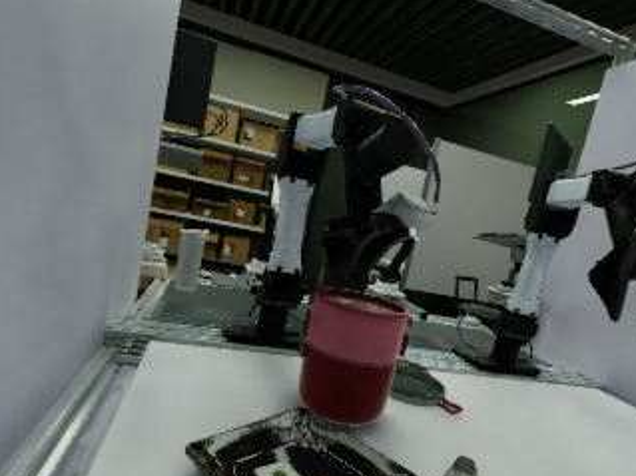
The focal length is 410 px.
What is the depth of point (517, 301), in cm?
99.7
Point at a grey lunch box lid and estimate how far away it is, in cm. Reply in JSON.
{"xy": [405, 387], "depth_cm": 74.9}
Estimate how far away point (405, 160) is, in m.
0.55
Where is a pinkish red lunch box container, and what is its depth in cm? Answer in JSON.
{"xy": [379, 335], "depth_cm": 57.2}
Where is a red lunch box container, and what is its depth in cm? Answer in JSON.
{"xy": [319, 381], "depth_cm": 59.0}
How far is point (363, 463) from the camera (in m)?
0.49
